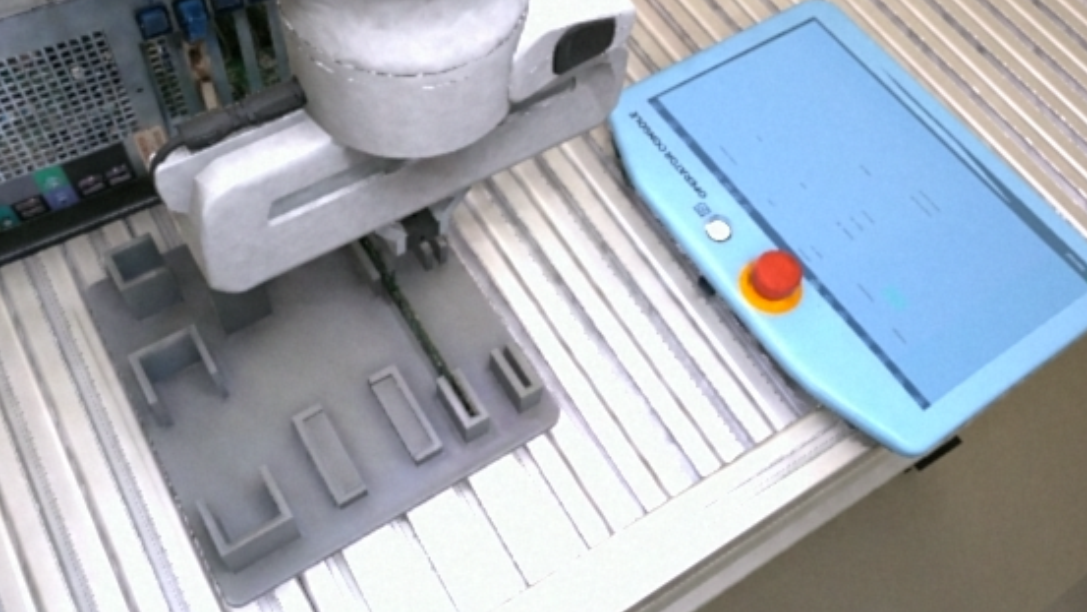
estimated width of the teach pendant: 29.6 centimeters
